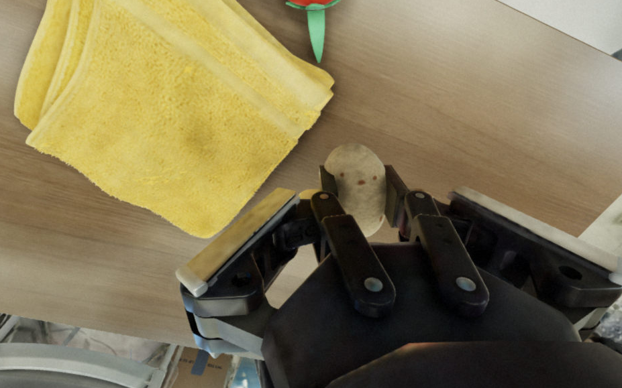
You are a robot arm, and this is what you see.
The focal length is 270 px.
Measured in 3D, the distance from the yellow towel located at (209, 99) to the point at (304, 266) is 18.8 centimeters.
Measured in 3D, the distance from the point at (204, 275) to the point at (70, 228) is 27.9 centimeters.
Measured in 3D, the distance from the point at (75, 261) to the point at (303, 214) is 30.0 centimeters.
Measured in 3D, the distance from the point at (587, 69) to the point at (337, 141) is 19.3 centimeters.
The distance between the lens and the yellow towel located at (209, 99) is 19.4 centimeters.
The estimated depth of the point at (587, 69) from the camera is 20.1 centimeters.
